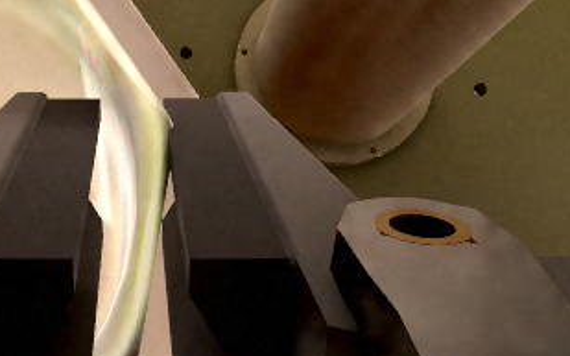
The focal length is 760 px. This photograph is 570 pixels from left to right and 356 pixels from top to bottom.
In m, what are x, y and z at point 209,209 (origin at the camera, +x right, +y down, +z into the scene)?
(-0.007, 0.003, 0.067)

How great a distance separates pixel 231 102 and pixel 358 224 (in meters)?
0.054

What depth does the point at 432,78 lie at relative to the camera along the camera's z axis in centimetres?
59.5

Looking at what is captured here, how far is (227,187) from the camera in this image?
0.073 meters

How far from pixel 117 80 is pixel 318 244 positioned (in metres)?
0.043

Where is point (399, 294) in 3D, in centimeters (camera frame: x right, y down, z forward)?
(0.6, 0.6, 4.2)

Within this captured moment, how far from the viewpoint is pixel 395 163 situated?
0.765m

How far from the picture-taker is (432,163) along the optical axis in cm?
77.2

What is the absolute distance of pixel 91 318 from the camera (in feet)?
0.271

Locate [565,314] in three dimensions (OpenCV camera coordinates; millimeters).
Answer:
(14, 7, 43)

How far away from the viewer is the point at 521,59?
2.675 ft

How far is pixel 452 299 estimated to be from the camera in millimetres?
42

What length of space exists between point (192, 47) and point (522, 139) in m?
0.330

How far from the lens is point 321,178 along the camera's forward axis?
7.4cm

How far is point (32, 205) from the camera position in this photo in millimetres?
65
